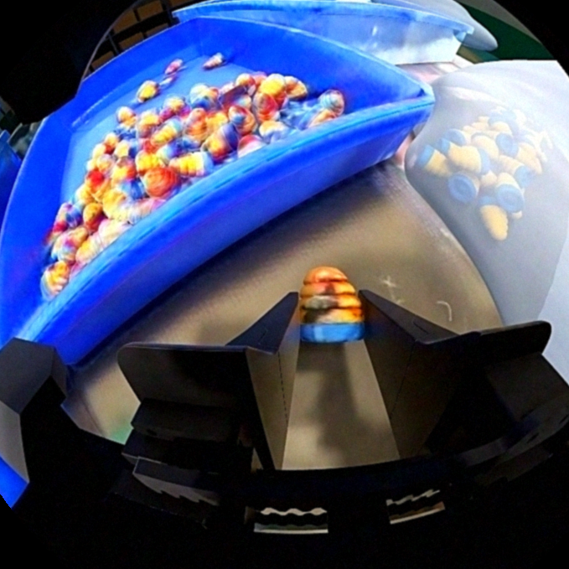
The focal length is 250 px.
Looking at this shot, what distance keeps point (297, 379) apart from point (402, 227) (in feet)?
0.389

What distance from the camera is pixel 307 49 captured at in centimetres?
16.8

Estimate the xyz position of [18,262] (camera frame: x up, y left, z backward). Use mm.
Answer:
(20, 226, -124)

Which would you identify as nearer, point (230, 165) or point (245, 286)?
point (230, 165)

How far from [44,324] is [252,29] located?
363mm

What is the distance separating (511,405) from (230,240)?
152mm

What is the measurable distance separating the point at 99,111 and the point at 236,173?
0.490 metres

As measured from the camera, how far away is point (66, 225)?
0.184 meters

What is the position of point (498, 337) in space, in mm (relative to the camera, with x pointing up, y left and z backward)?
(-10, -41, -34)

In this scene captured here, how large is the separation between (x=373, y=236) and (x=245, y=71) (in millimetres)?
312

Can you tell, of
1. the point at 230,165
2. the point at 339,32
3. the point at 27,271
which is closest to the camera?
the point at 230,165

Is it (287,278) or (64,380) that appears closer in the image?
(64,380)

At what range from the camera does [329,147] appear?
10.6 cm

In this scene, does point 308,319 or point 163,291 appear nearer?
point 308,319

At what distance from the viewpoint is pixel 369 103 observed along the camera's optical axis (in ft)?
0.537

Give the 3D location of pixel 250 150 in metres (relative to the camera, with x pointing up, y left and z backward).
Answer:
(0.096, 0.025, -0.161)

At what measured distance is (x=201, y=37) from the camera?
28.3 centimetres

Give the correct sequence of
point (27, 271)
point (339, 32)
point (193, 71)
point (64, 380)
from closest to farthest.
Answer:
point (64, 380) < point (27, 271) < point (339, 32) < point (193, 71)

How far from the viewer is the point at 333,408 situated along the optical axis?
0.120 meters

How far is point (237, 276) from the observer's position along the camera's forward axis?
153mm

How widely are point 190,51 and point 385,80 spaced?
0.421m

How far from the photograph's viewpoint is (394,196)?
16.2 cm

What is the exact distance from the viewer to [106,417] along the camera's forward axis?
128 mm
